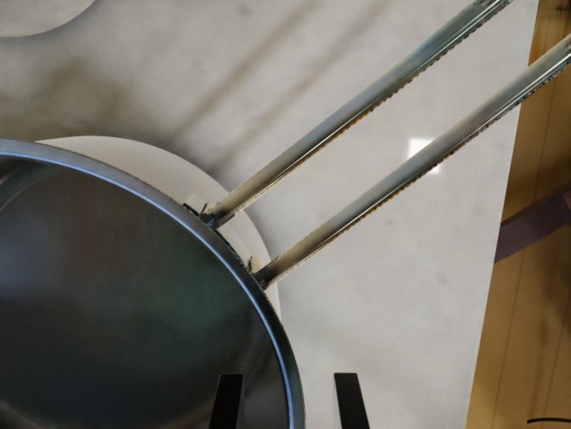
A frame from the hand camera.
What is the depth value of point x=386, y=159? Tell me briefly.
Its depth is about 23 cm.
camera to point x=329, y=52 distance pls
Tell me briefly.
That's 22 cm.
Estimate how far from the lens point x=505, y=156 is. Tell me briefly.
23 cm.
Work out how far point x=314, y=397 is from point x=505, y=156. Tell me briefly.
Best guess: 15 cm.
